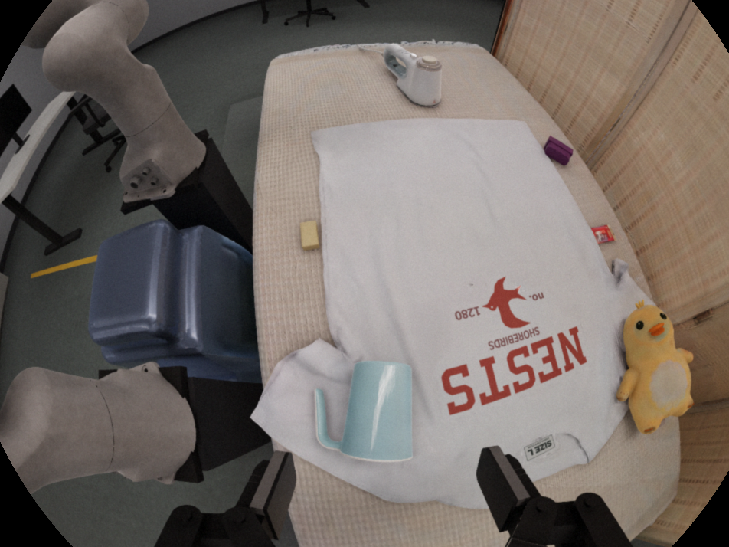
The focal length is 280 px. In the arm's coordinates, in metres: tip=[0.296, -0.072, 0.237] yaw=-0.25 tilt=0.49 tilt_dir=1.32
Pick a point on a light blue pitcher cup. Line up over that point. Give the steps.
Light blue pitcher cup: pixel (377, 406)
Where the gripper would land: (379, 420)
Error right in the image ≈ -0.002 m
Error up in the image ≈ 0.014 m
Image right, in the arm's axes = (cos(yaw), sin(yaw)) = (cos(-0.25), sin(-0.25)) = (0.969, -0.247)
Image up, in the arm's axes = (-sin(yaw), cos(yaw)) = (0.247, 0.969)
Move = error right · image right + error up · image up = -0.002 · (0.969, -0.247) + 0.014 · (0.247, 0.969) = (0.002, 0.014) m
Goal = tip + move = (0.296, -0.072) + (0.002, 0.014) = (0.298, -0.058) m
Length of the move = √(0.002² + 0.014²) = 0.014 m
Lined up to begin with (within 0.02 m)? 0.014 < 0.02, so yes
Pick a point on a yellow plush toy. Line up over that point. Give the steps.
Yellow plush toy: pixel (666, 378)
Where the gripper would land: (379, 420)
Error right in the image ≈ 0.421 m
Error up in the image ≈ -0.020 m (measured in the arm's xy plane; from this camera angle, the point appears above the landing spot)
Image right, in the arm's axes = (cos(yaw), sin(yaw)) = (cos(-0.25), sin(-0.25)) = (0.969, -0.247)
Image up, in the arm's axes = (-sin(yaw), cos(yaw)) = (0.247, 0.969)
Move = error right · image right + error up · image up = 0.421 · (0.969, -0.247) + (-0.020) · (0.247, 0.969) = (0.403, -0.123) m
Goal = tip + move = (0.296, -0.072) + (0.403, -0.123) = (0.699, -0.195) m
Length of the move = √(0.403² + (-0.123)²) = 0.421 m
Lined up to begin with (within 0.02 m)? 0.421 ≥ 0.02, so no
